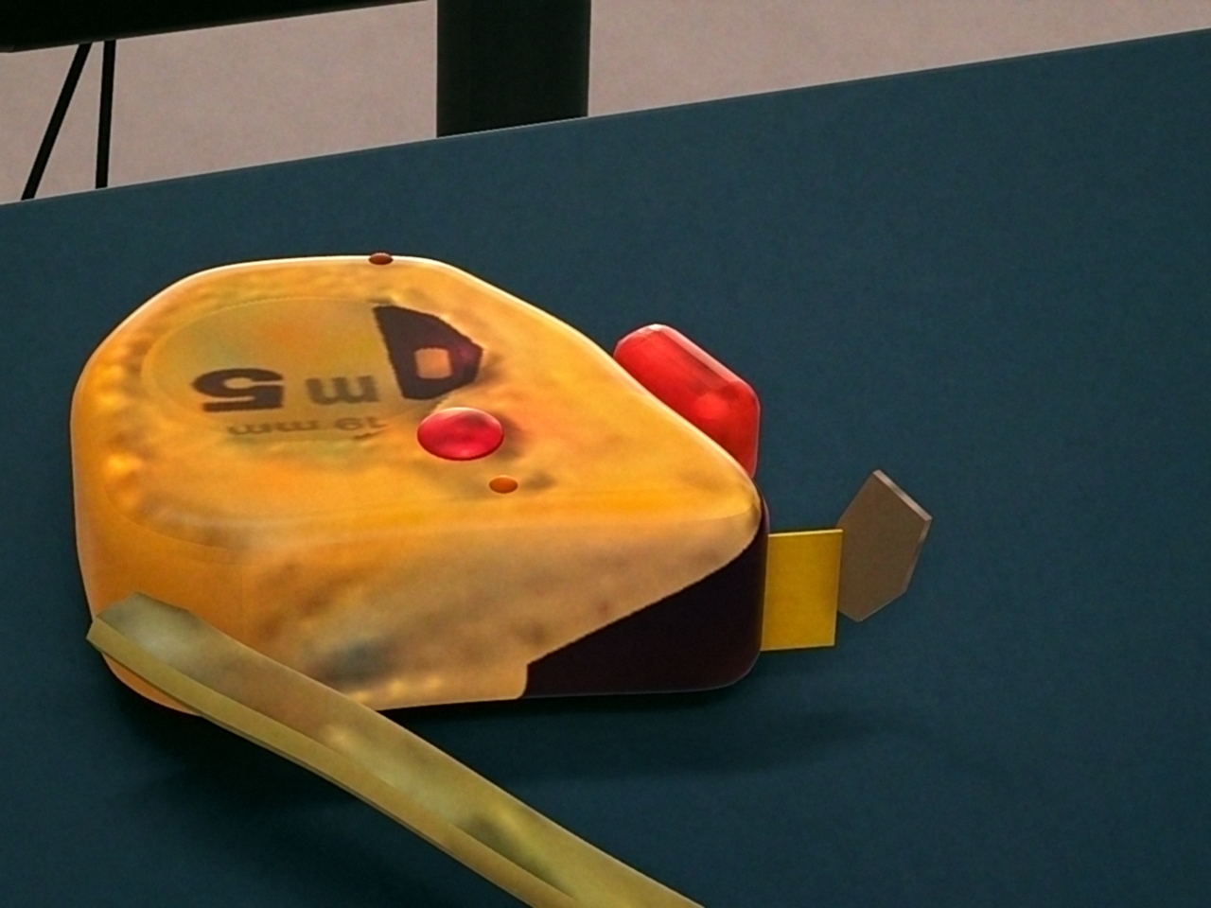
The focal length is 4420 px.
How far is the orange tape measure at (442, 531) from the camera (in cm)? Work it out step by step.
Physical span ~ 9.0 cm
Edges: (99, 345), (727, 685)
Apparent span = sqrt((727 - 99)**2 + (685 - 345)**2) = 714 px
Distance = focal length * physical span / apparent span = 4420 * 9.0 / 714 = 55.7 cm
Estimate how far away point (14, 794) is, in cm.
54.1
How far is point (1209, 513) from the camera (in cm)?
59.3
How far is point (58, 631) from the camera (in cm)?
56.6
